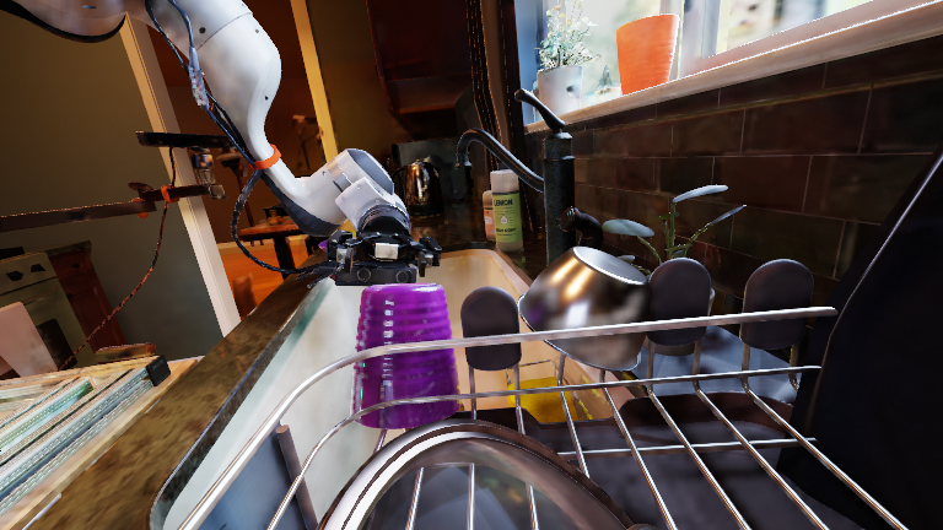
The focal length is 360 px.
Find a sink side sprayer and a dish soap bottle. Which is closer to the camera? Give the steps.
Sink side sprayer: at (589, 231), depth: about 48.9 cm
Dish soap bottle: at (506, 188), depth: about 76.6 cm
Comparison: 48.9 < 76.6
Answer: sink side sprayer
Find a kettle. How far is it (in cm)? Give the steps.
Pixel: (430, 203)
Edges: (415, 162), (420, 215)
Size in the image = sqrt((420 - 415)^2 + (215 - 162)^2) = 53 px
Physical size: about 21.3 cm
Depth = focal length * physical size / size in the image = 360 * 21.3 / 53 = 144.7 cm
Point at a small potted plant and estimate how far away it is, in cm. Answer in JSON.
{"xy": [720, 188], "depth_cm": 30.4}
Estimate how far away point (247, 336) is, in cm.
52.7
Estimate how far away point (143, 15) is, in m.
0.445
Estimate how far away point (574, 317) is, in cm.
21.5
